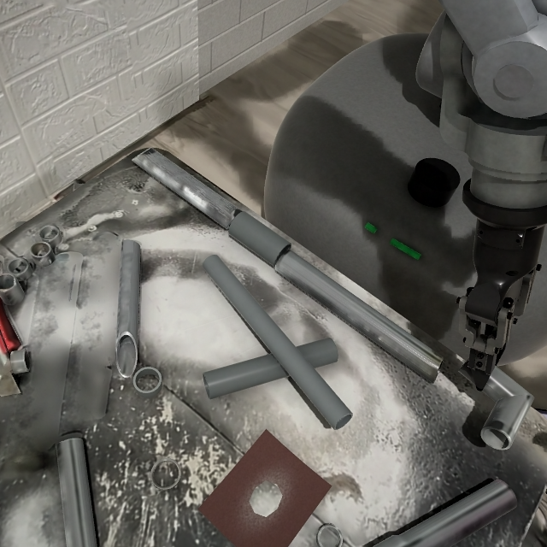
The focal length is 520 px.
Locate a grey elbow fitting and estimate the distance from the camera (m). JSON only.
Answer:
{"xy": [521, 400], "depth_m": 0.472}

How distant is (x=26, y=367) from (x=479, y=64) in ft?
1.51

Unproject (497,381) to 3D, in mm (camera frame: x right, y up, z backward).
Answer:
(207, -100, -481)

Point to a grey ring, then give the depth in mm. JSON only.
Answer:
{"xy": [138, 373], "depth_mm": 501}

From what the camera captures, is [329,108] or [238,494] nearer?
[238,494]

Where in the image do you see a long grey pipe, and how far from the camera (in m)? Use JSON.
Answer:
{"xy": [218, 272], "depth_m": 0.559}

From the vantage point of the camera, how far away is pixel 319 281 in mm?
565

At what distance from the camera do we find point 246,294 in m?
0.54

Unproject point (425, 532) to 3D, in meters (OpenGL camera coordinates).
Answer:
(0.127, -0.217, -0.436)

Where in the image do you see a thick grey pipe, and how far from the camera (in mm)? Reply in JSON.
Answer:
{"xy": [418, 352], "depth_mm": 531}

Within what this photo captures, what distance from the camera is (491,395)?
1.596 feet

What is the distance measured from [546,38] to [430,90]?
1.529ft

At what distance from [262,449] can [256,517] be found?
0.188 ft

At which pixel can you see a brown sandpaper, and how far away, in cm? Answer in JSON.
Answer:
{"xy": [238, 486], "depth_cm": 46.4}

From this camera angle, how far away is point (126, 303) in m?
0.53

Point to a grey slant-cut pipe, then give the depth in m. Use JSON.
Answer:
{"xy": [125, 354], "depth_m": 0.519}

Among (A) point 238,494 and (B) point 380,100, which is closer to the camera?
(A) point 238,494

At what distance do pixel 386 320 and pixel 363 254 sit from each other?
167 millimetres

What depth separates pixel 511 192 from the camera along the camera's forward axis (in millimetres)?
363

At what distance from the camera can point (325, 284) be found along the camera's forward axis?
0.56 m

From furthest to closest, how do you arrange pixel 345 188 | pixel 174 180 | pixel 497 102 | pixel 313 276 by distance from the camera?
pixel 345 188
pixel 174 180
pixel 313 276
pixel 497 102

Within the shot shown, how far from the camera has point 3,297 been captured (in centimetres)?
52.5

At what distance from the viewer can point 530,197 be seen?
0.36 m
